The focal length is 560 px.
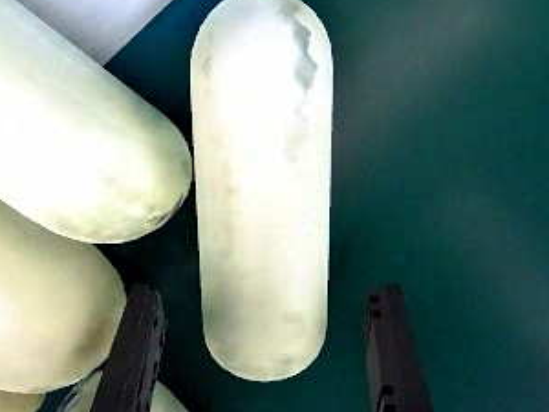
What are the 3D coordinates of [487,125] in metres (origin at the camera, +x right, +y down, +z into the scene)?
(0.057, -0.022, 0.147)

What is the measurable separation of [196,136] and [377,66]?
56 millimetres

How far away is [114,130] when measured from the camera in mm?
116

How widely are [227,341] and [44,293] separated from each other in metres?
0.04

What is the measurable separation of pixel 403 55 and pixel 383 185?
0.04 meters

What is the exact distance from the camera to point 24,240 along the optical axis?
134 millimetres

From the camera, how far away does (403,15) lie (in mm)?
139

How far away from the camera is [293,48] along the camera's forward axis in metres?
0.11

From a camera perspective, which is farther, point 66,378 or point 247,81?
point 66,378

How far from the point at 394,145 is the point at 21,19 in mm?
96

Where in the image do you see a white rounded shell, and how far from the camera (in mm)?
(271, 253), 113 mm

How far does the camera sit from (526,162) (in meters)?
0.15

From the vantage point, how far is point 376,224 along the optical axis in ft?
0.51

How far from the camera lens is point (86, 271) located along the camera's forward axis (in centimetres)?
14.6

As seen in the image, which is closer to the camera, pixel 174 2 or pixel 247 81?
pixel 247 81

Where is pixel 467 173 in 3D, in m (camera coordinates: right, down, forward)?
(0.053, -0.009, 0.151)

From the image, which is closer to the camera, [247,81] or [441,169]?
[247,81]

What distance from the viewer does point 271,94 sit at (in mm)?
106
